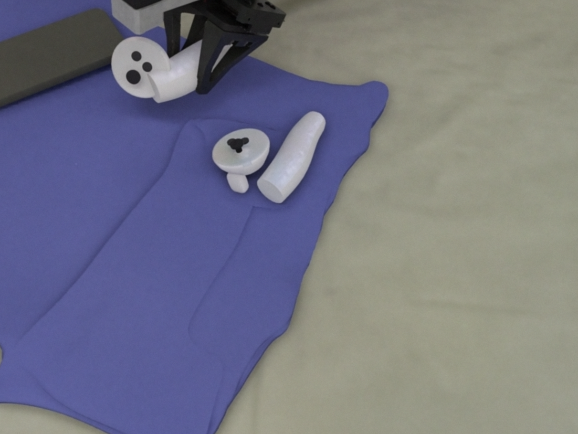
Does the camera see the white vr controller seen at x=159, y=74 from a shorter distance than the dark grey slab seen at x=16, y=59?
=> yes
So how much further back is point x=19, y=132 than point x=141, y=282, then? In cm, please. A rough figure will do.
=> 7 centimetres
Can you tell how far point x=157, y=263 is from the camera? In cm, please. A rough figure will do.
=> 48 centimetres
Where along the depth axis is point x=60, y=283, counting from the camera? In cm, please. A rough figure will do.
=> 48 centimetres
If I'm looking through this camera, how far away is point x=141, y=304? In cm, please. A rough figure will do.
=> 46 centimetres
